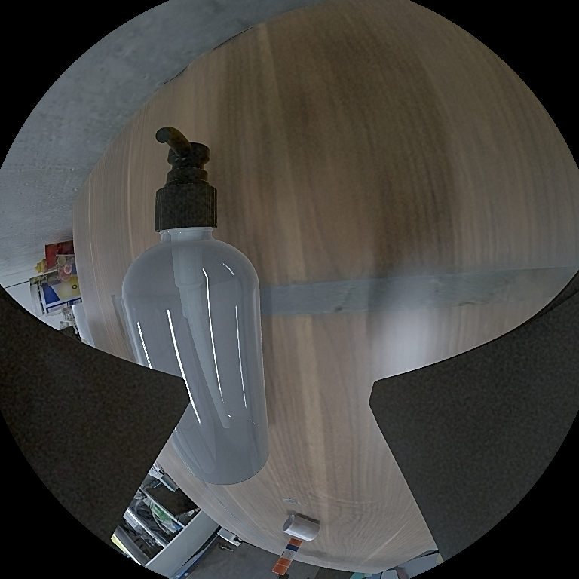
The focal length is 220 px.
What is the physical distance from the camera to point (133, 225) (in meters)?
0.168

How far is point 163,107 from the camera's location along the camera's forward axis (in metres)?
0.126

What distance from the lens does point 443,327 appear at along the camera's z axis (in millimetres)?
87

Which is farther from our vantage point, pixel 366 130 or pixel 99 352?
pixel 366 130

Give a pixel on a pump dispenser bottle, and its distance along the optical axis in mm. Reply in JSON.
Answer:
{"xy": [197, 319], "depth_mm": 70}

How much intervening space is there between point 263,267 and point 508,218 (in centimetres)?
13.6

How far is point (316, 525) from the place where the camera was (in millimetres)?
173

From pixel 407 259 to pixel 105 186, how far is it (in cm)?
33.7

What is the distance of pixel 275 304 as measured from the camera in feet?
0.399

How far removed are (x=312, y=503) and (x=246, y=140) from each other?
35.6 cm

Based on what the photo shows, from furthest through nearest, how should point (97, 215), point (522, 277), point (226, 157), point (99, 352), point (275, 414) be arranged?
point (97, 215), point (275, 414), point (226, 157), point (522, 277), point (99, 352)

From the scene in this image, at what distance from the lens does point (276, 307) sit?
0.122 meters

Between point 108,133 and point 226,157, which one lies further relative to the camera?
point 108,133

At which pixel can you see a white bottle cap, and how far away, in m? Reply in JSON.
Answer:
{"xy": [306, 528], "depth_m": 0.165}

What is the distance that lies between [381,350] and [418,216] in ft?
0.227

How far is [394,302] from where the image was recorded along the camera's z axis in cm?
9.6

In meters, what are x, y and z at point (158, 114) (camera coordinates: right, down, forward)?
(-0.124, -0.167, 0.130)

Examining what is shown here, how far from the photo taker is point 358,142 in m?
0.084

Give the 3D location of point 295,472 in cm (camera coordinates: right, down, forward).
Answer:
(0.5, 17.8, 15.7)
